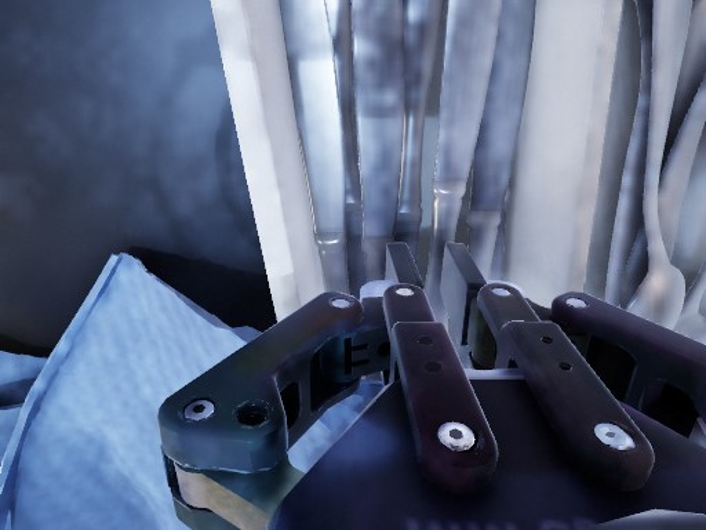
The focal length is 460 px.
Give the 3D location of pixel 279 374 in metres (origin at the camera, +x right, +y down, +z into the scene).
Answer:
(-0.016, 0.023, 0.097)

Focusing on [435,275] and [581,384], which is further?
[435,275]

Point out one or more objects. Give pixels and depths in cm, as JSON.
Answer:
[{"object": "knife", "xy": [306, 72], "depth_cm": 14.9}, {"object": "spoon", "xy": [657, 302], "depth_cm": 17.2}]

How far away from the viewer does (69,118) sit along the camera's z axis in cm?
16.6

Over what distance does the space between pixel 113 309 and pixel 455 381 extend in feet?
0.470

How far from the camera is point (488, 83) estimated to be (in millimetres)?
154

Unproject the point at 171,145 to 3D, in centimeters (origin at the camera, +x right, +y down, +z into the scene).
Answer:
(-6.8, -4.5, 17.1)

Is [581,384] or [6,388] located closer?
[581,384]

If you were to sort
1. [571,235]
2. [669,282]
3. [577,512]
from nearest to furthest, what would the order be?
[577,512] → [571,235] → [669,282]

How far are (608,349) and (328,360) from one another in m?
0.075

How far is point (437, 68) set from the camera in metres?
0.159

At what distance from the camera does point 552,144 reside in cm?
14.6

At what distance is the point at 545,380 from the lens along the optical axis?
0.087m

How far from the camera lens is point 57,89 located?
0.530 ft

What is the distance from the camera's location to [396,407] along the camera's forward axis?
88 mm

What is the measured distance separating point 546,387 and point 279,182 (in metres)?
0.088

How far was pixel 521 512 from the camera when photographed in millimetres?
68

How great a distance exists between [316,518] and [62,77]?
6.64 inches
